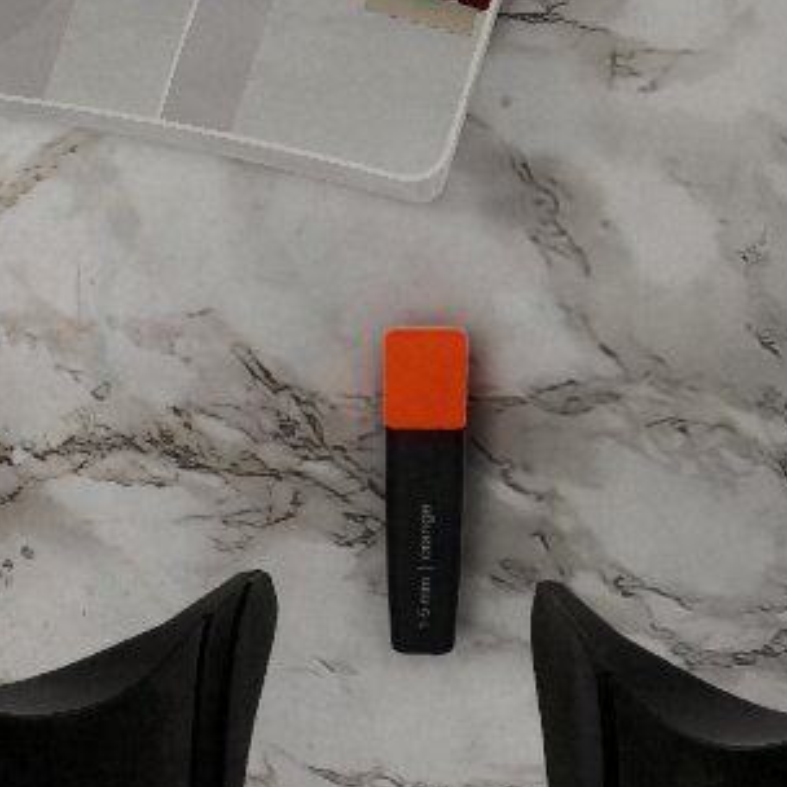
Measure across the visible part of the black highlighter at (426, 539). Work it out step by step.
Actual size ≈ 2.3 cm
Edges: (386, 539), (463, 539)
Size in pixels = 463 - 386 = 77 px
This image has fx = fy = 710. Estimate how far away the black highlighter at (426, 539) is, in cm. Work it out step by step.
Distance from the camera = focal length × actual size / size in pixels = 710 × 2.3 / 77 = 21.2 cm
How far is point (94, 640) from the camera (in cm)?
24.0
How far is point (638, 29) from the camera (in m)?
0.192
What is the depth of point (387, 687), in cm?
24.0
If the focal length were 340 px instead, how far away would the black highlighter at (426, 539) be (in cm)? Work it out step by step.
Distance from the camera = focal length × actual size / size in pixels = 340 × 2.3 / 77 = 10.2 cm
